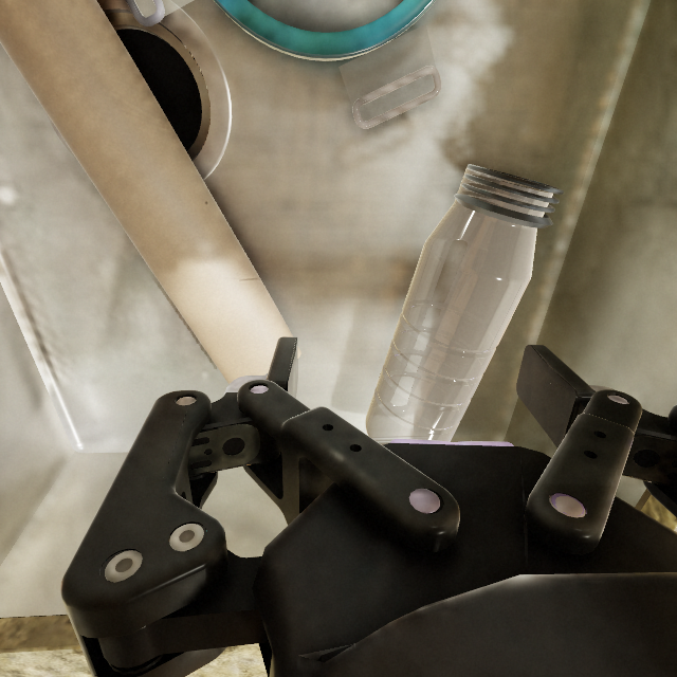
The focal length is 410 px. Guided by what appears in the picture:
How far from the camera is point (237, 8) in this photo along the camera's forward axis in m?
0.199

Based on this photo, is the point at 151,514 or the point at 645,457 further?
the point at 645,457

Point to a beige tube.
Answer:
[168, 214]

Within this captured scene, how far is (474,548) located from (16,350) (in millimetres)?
331

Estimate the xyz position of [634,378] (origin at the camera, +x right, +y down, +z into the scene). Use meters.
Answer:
(0.165, 0.022, 0.228)

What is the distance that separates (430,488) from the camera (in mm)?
75

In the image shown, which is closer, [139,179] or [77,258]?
[139,179]

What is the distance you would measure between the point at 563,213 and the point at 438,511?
275mm

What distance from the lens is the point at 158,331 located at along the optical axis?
1.011 feet

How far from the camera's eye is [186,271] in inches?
9.77

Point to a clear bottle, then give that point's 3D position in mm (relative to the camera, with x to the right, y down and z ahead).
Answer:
(439,309), at (61, -18, 246)

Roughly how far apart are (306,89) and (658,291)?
0.220 m

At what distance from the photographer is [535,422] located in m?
0.327

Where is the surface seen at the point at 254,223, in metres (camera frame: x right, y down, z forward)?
(-0.056, -0.076, 0.273)

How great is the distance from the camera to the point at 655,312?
0.703 ft

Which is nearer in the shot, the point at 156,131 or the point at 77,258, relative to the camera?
the point at 156,131

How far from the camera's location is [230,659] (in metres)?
0.250

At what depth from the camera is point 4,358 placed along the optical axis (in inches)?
10.85

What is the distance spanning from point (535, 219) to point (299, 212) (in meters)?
0.142
